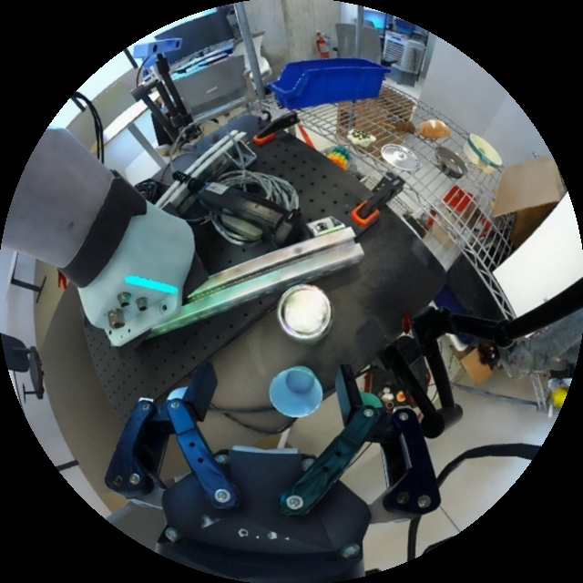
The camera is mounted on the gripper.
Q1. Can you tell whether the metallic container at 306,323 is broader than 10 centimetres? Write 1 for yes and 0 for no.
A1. 0

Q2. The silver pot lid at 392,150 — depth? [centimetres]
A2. Roughly 35.3 centimetres from the viewpoint.

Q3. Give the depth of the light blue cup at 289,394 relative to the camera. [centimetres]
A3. 22.7 centimetres from the camera.

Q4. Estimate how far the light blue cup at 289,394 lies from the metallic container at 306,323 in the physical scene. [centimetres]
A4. Looks like 10.3 centimetres.

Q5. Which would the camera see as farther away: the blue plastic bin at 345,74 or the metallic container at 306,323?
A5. the blue plastic bin

